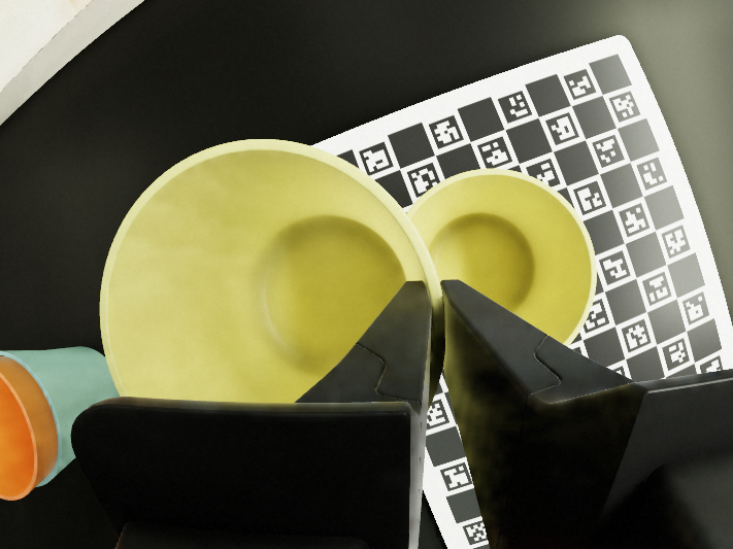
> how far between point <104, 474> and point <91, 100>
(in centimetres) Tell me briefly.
Straight line: 33.7 centimetres.
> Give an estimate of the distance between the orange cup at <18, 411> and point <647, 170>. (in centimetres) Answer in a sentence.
I'd say 40.1 centimetres.
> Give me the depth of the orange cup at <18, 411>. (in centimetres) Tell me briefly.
Approximately 27.1 centimetres.
